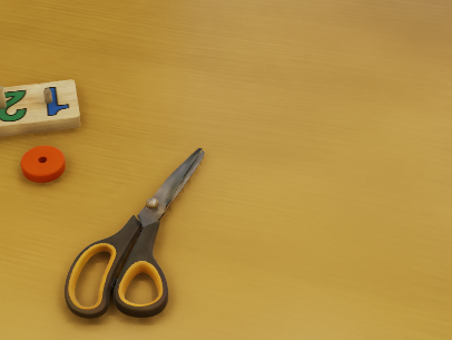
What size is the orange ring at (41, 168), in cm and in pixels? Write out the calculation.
Physical size: about 3.8 cm
Edge pixels: (20, 163), (65, 163)
Apparent size = 65 - 20 = 45 px
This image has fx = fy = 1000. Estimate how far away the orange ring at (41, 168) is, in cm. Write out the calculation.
Distance = focal length * physical size / apparent size = 1000 * 3.8 / 45 = 84.4 cm
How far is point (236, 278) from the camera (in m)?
0.74
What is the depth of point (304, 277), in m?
0.74
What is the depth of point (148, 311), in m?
0.71
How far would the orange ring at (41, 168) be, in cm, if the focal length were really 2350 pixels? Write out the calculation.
Distance = focal length * physical size / apparent size = 2350 * 3.8 / 45 = 198.4 cm
